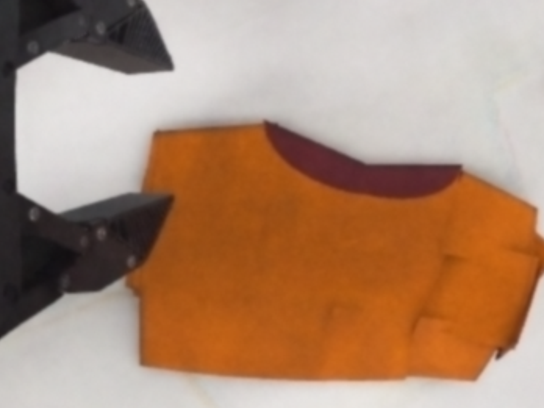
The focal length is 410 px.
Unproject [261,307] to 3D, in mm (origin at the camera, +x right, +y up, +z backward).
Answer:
(-8, -76, -298)

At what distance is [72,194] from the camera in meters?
0.29

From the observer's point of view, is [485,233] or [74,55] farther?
[485,233]

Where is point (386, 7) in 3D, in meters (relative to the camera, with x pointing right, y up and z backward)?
(0.089, 0.156, -0.289)

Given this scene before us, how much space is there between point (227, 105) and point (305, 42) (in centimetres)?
7.5

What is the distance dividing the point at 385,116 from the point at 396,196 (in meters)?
0.06

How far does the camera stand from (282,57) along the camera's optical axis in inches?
11.31

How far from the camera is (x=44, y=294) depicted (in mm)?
108

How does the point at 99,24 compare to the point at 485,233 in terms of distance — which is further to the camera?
the point at 485,233

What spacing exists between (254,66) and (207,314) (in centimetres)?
18.5

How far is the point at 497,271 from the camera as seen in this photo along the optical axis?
294 millimetres

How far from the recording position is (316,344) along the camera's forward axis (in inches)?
12.32

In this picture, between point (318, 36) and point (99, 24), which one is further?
point (318, 36)

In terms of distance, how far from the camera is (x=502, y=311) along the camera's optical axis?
0.29m

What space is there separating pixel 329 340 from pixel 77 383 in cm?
22.3

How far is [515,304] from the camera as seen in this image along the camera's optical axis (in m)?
0.28

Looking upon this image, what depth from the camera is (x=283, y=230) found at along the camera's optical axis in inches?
11.58
